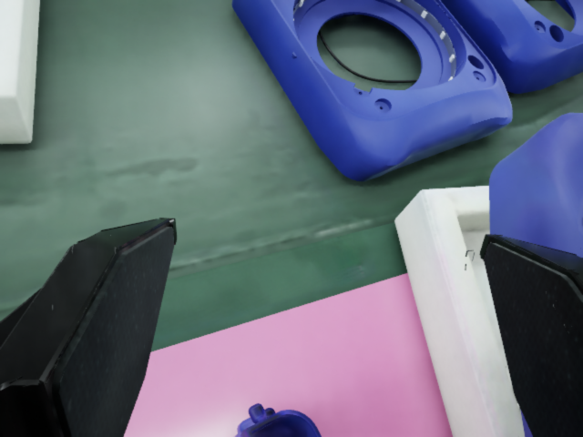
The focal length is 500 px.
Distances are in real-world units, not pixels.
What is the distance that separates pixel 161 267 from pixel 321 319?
23.2 cm

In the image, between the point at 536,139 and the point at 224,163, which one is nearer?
the point at 536,139

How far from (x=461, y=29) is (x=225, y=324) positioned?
0.326m

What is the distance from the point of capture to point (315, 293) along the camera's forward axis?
1.073 feet

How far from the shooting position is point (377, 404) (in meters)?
0.300

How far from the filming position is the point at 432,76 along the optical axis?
43.6cm

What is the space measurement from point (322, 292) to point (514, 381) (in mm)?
241

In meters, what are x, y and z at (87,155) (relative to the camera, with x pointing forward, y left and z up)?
(0.353, 0.143, 0.045)

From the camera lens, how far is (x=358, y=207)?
1.258 ft

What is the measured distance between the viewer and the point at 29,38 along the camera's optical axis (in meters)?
0.347

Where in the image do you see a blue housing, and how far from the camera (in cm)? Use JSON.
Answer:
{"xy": [434, 125], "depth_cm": 36.7}

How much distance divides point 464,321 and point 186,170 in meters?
0.213

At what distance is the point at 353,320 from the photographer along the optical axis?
32.2 centimetres

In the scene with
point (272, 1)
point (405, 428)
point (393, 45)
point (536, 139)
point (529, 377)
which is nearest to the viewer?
point (529, 377)

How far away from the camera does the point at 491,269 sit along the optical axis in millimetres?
101

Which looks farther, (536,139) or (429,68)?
(429,68)

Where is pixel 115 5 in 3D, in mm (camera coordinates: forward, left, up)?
(426, 149, 181)

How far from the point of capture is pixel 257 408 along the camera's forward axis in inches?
9.22
